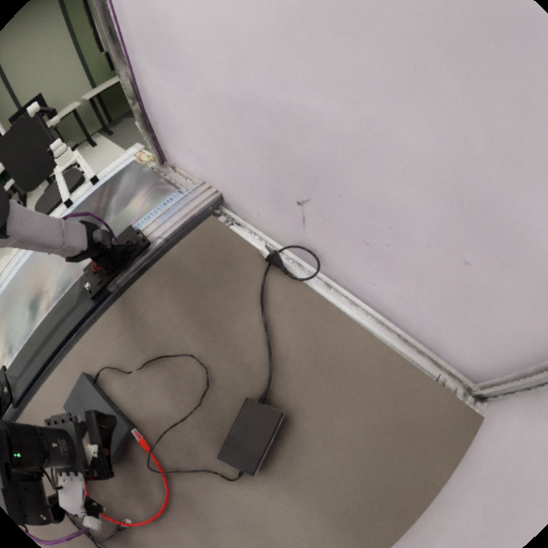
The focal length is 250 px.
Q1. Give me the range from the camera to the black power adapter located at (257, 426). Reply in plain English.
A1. Its depth is about 12.2 in.

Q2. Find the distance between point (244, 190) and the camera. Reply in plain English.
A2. I'd estimate 20.0 in.

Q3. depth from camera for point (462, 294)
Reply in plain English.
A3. The camera is 10.5 in from point (462, 294).

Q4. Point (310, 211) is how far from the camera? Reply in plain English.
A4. Roughly 15.7 in.

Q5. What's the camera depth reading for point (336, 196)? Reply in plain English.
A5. Somewhere near 13.0 in.

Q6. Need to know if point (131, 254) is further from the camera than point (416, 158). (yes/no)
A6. Yes

